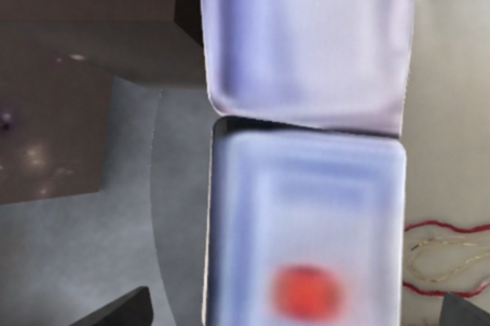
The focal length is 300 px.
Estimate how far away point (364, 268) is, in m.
0.099
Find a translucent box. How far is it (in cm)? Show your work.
Pixel: (308, 277)
Edge pixels: (207, 285), (401, 292)
Size in pixels = sqrt((401 - 207)^2 + (292 - 285)^2) = 194 px
True size ≈ 6.5 cm
Distance = focal length * true size / size in pixels = 300 * 6.5 / 194 = 10.1 cm
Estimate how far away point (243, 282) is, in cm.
10.3
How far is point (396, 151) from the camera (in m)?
0.098
